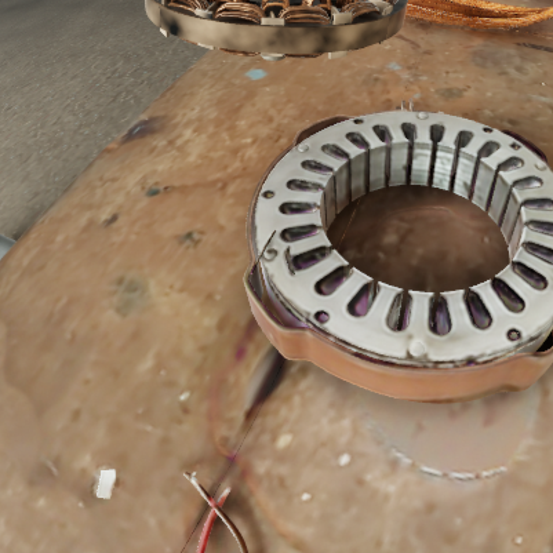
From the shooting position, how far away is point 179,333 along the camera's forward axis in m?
0.192

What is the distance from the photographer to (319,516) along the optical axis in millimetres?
148

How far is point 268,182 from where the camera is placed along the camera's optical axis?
20.2 centimetres

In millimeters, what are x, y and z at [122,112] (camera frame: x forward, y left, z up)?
(1199, 425, 447)

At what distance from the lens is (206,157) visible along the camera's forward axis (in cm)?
25.6

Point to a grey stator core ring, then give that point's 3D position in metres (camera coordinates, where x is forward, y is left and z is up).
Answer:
(480, 357), at (0.141, -0.065, -0.027)

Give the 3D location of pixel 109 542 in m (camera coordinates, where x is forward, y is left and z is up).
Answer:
(0.143, 0.056, -0.096)

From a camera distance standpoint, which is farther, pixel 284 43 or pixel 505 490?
pixel 284 43

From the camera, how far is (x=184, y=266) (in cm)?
21.2

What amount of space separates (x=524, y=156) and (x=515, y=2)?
12.12 inches

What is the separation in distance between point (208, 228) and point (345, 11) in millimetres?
118

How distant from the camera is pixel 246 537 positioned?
145 millimetres

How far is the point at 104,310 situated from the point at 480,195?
18.1cm

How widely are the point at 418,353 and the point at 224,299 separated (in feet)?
0.292

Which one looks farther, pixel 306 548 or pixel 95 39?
pixel 95 39

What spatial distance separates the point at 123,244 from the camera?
0.727 ft

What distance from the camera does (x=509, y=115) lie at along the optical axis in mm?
263

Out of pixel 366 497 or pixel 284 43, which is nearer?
pixel 366 497
